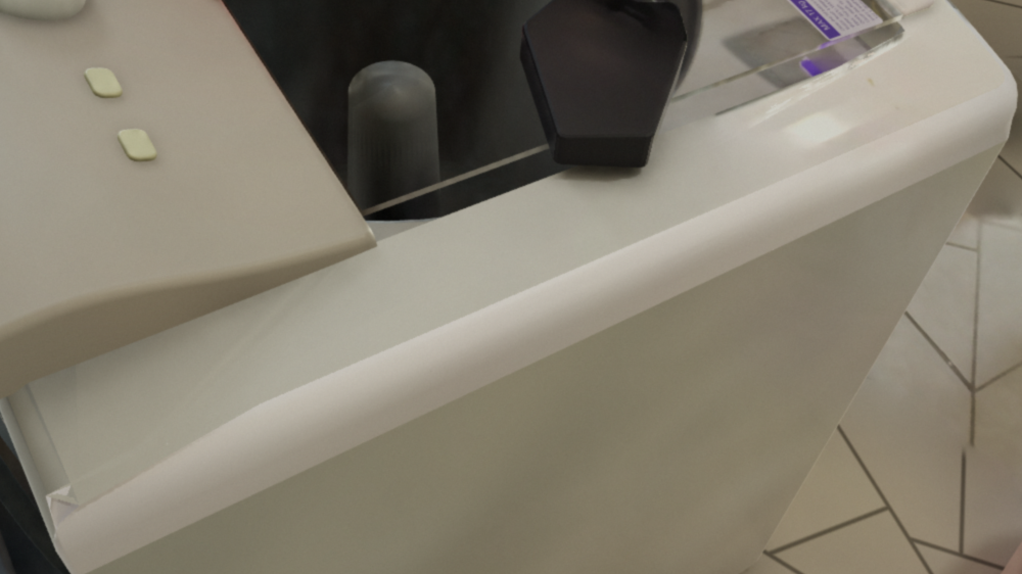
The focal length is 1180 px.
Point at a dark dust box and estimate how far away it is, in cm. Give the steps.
Location: (591, 44)
Edges: (520, 46), (670, 99)
Apparent span = √((670 − 520)² + (99 − 46)²) = 159 px
Real span ≈ 9.9 cm
Distance = focal length × real span ÷ apparent span = 1180 × 9.9 ÷ 159 = 73.5 cm
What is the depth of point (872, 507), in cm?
158.6
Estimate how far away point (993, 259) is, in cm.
186.3
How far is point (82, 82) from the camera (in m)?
0.637
